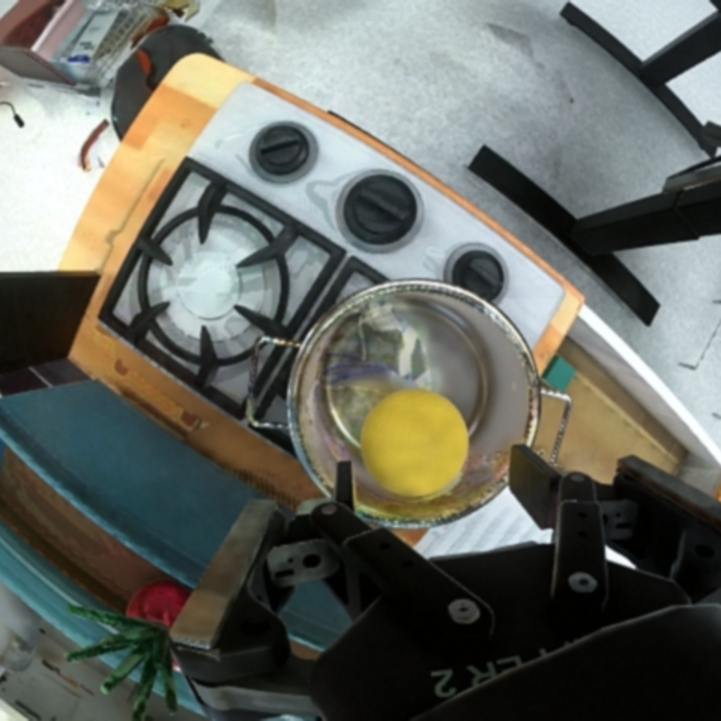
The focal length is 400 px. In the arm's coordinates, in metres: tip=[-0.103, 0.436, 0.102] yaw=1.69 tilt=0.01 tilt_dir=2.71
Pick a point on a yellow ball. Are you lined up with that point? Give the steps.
Yellow ball: pixel (403, 458)
Spot straight below the gripper: (420, 447)
Error right in the picture: about -0.010 m
Error up in the picture: about -0.006 m
Picture right, in the arm's axes = (cos(yaw), sin(yaw)) = (cos(1.69), sin(1.69)) = (-0.119, 0.993)
Picture up, in the arm's axes = (-sin(yaw), cos(yaw)) = (-0.993, -0.119)
Move = error right * picture right + error up * picture up = -0.010 * (-0.119, 0.993) + (-0.006) * (-0.993, -0.119) = (0.007, -0.009) m
Goal = tip + move = (-0.103, 0.436) + (0.007, -0.009) = (-0.096, 0.427) m
Length of the move = sqrt(0.007^2 + (-0.009)^2) = 0.011 m
Lined up (within 0.02 m)? 0.011 < 0.02, so yes
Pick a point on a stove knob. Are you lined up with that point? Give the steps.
Stove knob: pixel (376, 212)
Spot straight below the gripper: (420, 447)
Error right in the picture: about -0.012 m
Error up in the picture: about 0.128 m
Picture right, in the arm's axes = (cos(yaw), sin(yaw)) = (cos(1.69), sin(1.69)) = (-0.119, 0.993)
Picture up, in the arm's axes = (-sin(yaw), cos(yaw)) = (-0.993, -0.119)
Move = error right * picture right + error up * picture up = -0.012 * (-0.119, 0.993) + 0.128 * (-0.993, -0.119) = (-0.126, -0.027) m
Goal = tip + move = (-0.103, 0.436) + (-0.126, -0.027) = (-0.229, 0.409) m
Length of the move = sqrt((-0.126)^2 + (-0.027)^2) = 0.129 m
Lined up (within 0.02 m)? 0.129 >= 0.02, so no
